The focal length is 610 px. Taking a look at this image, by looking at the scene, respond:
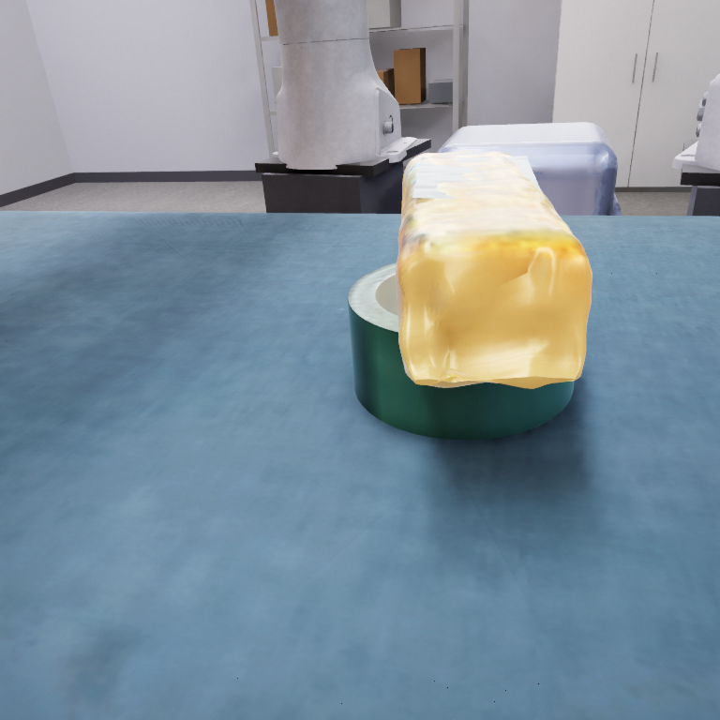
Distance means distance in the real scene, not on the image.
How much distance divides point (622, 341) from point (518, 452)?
113mm

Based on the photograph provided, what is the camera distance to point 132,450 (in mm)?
250

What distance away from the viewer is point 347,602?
0.576 feet

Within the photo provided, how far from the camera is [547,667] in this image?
154mm

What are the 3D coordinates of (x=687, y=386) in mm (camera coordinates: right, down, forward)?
(143, 12, 267)

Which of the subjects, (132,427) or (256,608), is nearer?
(256,608)

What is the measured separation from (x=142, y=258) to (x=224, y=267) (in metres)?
0.081

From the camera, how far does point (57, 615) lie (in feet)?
0.584

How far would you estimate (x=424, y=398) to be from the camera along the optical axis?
0.778ft

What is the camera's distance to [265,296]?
39.5 cm

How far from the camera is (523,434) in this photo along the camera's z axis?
9.56 inches

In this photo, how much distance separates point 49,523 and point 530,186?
0.209 metres

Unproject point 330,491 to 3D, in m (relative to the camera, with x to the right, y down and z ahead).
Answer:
(-0.011, 0.047, 0.219)

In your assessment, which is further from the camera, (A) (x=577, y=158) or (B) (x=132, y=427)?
(A) (x=577, y=158)

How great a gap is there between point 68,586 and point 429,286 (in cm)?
14.3

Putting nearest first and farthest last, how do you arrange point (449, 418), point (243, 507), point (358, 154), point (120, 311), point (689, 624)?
point (689, 624), point (243, 507), point (449, 418), point (120, 311), point (358, 154)

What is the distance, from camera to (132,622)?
17.4 centimetres
